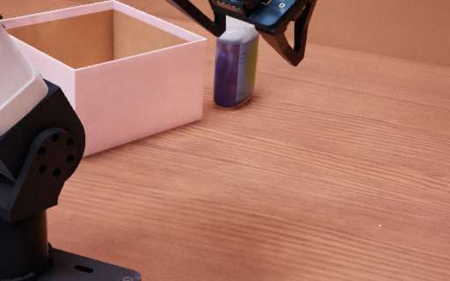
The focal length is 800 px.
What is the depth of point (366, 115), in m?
1.024
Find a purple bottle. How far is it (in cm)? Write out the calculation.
Location: (243, 67)
Opposite edges: (233, 107), (238, 26)
Apparent size = √((238 − 233)² + (107 − 26)²) = 81 px
True size ≈ 10.3 cm
Depth = focal length × true size ÷ apparent size = 800 × 10.3 ÷ 81 = 101.7 cm
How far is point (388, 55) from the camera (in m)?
1.232
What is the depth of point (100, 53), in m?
1.065
